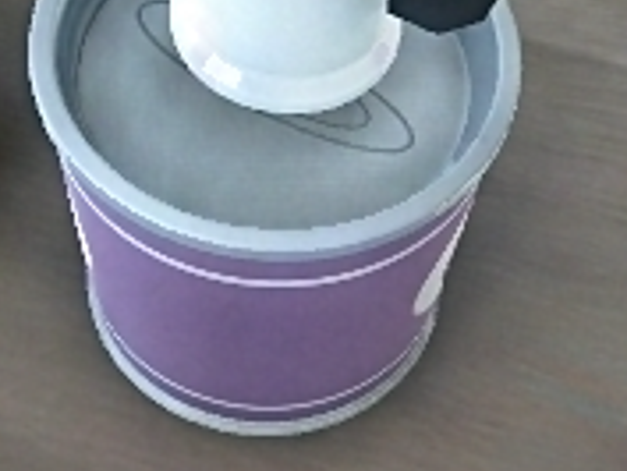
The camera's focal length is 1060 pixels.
depth check: point [462, 79] vs point [568, 193], which is farther
Answer:
Looking at point [462, 79] and point [568, 193], the one further back is point [568, 193].
How far is point [239, 143] away from point [44, 72]? Round it.
Answer:
Between point [239, 143] and point [44, 72], the distance is 1 inch.
Distance between point [462, 79] and point [568, 193] please
Round it.
Answer:
A straight line from point [462, 79] to point [568, 193] would be 3 inches long.
Checking: how far is point [44, 72] from my camera right now? Round it.
Answer:
Point [44, 72] appears at a camera distance of 5 inches.
Please report the distance between the lens and point [228, 175]. Round it.
Answer:
The photo places point [228, 175] at a depth of 5 inches.
